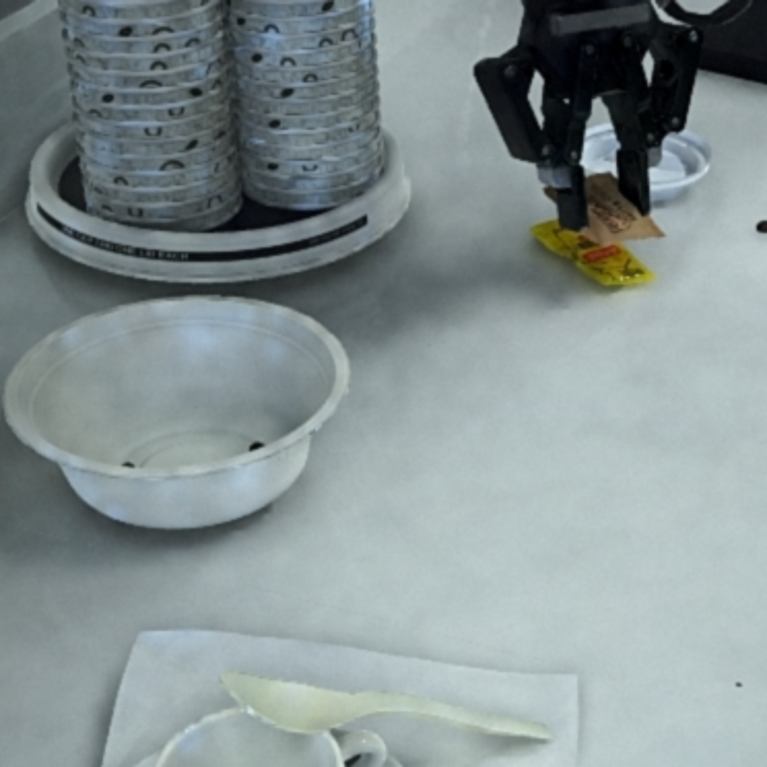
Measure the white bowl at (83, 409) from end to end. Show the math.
Physical size ~ 14.6 cm
Opposite edges: (2, 411), (335, 411)
Apparent size = 335 - 2 = 333 px
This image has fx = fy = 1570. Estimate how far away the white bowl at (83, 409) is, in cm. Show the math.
Depth = focal length * physical size / apparent size = 1570 * 14.6 / 333 = 68.8 cm
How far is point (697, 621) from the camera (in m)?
0.669
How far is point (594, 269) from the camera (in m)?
0.912
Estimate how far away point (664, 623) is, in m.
0.668
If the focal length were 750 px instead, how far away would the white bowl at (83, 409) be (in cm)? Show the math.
Depth = focal length * physical size / apparent size = 750 * 14.6 / 333 = 32.9 cm
